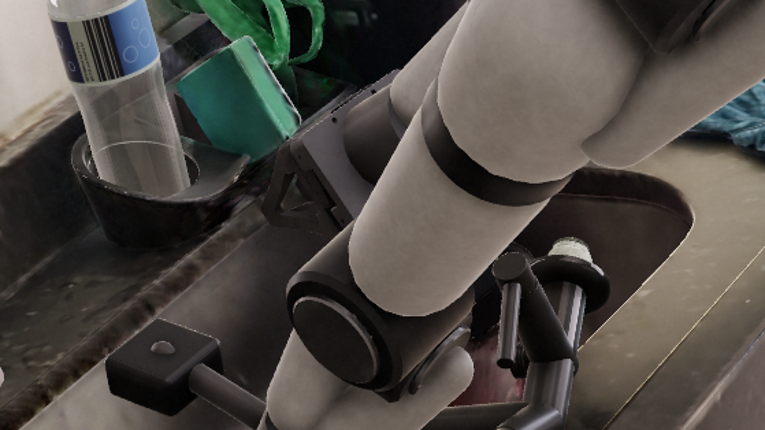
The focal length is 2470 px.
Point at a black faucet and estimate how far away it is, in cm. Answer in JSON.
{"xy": [554, 307], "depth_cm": 132.4}
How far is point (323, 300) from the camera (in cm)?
103.3
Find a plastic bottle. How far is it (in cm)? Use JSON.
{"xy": [152, 151], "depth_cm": 159.8}
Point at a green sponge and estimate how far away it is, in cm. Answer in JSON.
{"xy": [233, 96], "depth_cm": 162.6}
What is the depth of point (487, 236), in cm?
95.0
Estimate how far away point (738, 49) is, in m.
0.83
